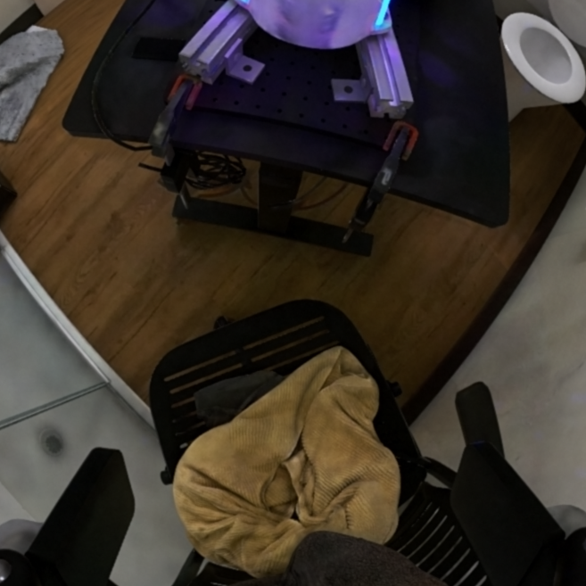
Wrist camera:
<question>Ranking the spot at pixel (x=473, y=340) and the spot at pixel (x=451, y=20) by distance from the camera, which comes out farther? Use a full sentence.</question>
<answer>Between the spot at pixel (x=473, y=340) and the spot at pixel (x=451, y=20), the greater distance from the camera belongs to the spot at pixel (x=473, y=340).</answer>
<question>Ranking the spot at pixel (x=349, y=191) and the yellow towel at (x=263, y=457) by distance from the camera, which comes out farther? Use a full sentence.</question>
<answer>Between the spot at pixel (x=349, y=191) and the yellow towel at (x=263, y=457), the greater distance from the camera belongs to the spot at pixel (x=349, y=191).</answer>
<question>Ranking the black chair at (x=166, y=416) and the spot at pixel (x=392, y=107) by distance from the camera, which comes out farther? Use a full sentence.</question>
<answer>Between the black chair at (x=166, y=416) and the spot at pixel (x=392, y=107), the greater distance from the camera belongs to the black chair at (x=166, y=416).</answer>
<question>Ranking the spot at pixel (x=526, y=302) and the spot at pixel (x=469, y=185) by distance from the camera, which comes out farther? Use a full sentence.</question>
<answer>Between the spot at pixel (x=526, y=302) and the spot at pixel (x=469, y=185), the greater distance from the camera belongs to the spot at pixel (x=526, y=302).</answer>
<question>I'd like the distance from the camera to the spot at pixel (x=105, y=88). Report lengths in inches. Use a full sentence.</question>
<answer>From where the picture was taken, the spot at pixel (x=105, y=88) is about 15.0 inches away.</answer>
